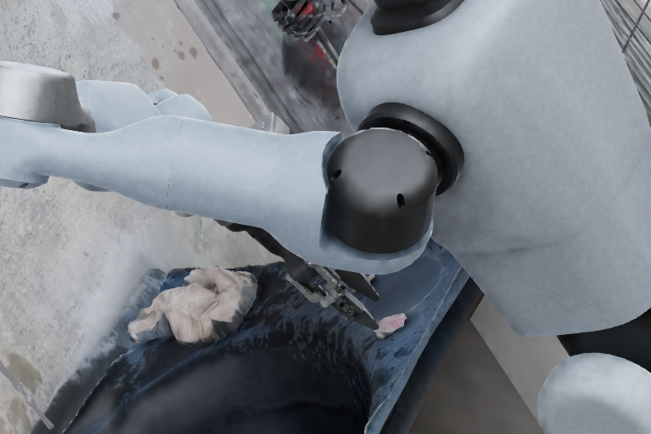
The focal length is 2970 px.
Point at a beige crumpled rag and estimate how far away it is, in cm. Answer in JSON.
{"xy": [220, 309], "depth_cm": 338.1}
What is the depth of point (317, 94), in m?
4.444
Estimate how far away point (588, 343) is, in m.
2.943
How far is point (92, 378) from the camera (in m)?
3.463
